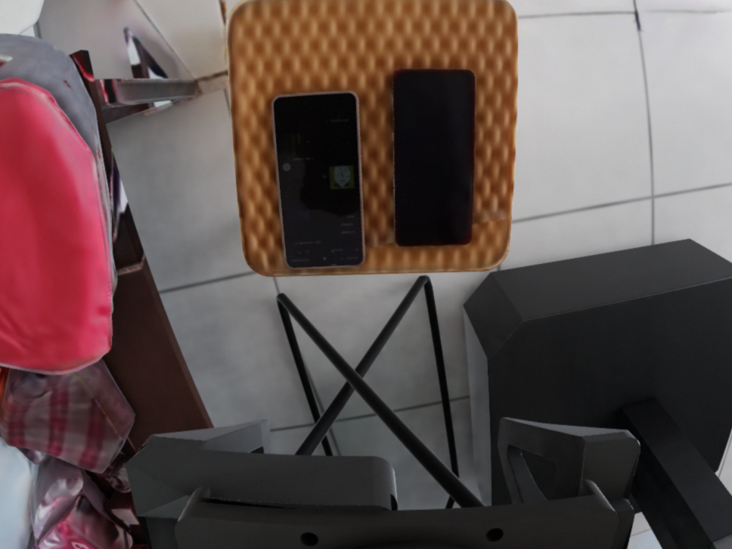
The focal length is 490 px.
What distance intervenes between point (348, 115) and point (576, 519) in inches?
15.32

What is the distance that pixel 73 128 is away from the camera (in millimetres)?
387

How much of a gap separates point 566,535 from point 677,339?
34.25 inches

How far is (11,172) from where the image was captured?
0.372m

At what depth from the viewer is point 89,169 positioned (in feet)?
1.313

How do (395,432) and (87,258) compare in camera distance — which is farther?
(395,432)

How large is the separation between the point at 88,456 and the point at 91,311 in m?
0.303

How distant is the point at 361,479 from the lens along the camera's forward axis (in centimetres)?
10.9

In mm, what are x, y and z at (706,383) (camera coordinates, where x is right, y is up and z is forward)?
(701, -223, 821)

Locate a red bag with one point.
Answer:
(38, 204)

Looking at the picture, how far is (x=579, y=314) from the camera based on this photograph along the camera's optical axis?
2.464 ft

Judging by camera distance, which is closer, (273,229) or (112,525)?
(273,229)

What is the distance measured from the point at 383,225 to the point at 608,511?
0.395 m

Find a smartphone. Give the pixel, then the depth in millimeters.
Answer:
(321,122), 425 millimeters

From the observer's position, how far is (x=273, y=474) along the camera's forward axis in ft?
0.372

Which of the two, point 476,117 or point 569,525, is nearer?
point 569,525

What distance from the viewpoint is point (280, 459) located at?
0.118 meters

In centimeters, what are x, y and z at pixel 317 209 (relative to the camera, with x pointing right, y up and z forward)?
(-4.5, 6.1, 45.4)

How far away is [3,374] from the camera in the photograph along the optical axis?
0.524 metres
